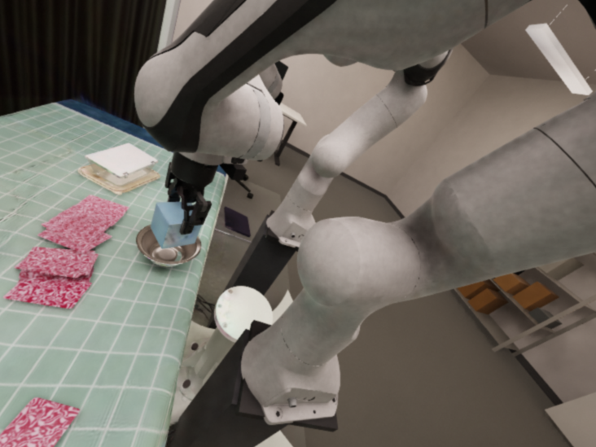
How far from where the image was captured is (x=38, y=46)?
0.742 metres

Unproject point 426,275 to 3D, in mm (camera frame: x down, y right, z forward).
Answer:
(64, 156, 275)

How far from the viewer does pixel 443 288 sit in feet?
0.915

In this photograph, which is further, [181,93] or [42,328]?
[42,328]

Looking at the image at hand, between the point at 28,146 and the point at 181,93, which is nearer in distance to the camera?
the point at 181,93

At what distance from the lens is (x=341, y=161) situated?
0.619 metres

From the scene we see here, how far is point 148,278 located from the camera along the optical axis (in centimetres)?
49.0

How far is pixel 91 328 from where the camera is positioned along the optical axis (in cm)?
38.1

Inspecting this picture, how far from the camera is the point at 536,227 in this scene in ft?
0.551

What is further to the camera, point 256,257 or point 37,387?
point 256,257

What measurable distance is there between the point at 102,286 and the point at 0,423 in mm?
204

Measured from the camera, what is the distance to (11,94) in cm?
79.4

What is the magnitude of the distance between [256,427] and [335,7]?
0.660 metres

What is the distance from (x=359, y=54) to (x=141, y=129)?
104.5 cm

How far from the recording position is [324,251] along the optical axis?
22.4cm

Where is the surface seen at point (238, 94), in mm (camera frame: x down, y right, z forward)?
(-146, -67, 259)

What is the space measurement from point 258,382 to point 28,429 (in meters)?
0.288
